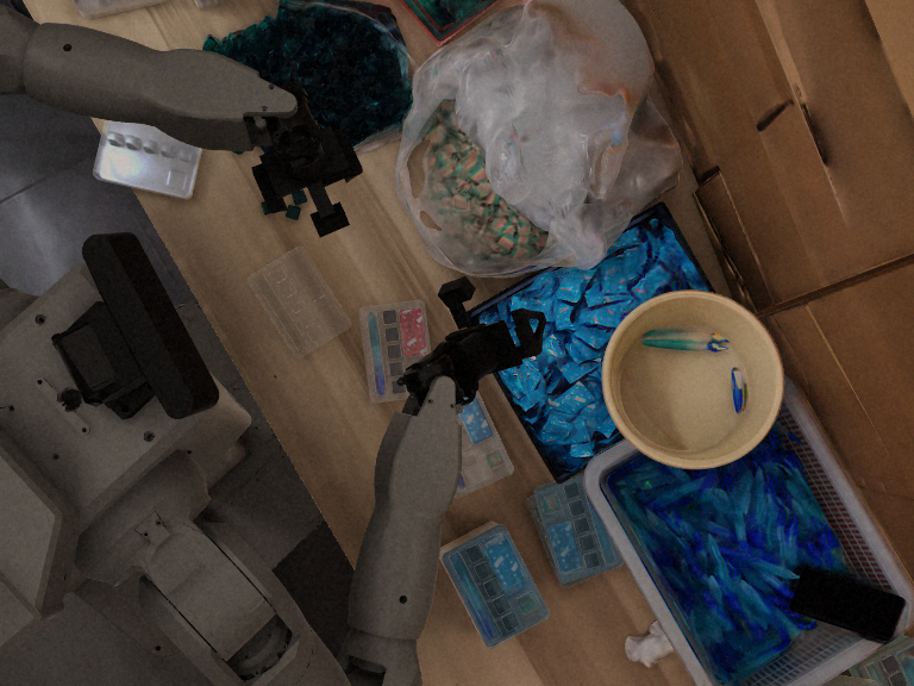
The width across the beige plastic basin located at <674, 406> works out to 0.26 m.
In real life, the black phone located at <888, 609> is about 0.16 m long.
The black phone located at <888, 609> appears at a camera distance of 1.87 m.
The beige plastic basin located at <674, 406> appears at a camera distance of 1.88 m.
